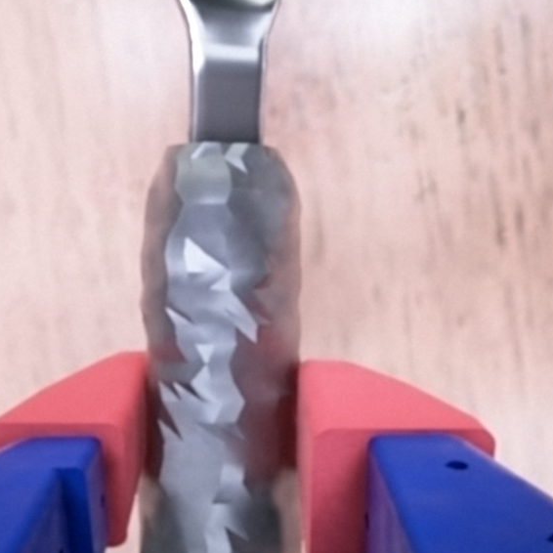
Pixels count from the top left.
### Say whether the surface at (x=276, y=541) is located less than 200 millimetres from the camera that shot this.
Yes.

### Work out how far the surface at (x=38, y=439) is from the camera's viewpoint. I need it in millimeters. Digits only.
63

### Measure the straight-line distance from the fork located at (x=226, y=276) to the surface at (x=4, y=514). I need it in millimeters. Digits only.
31

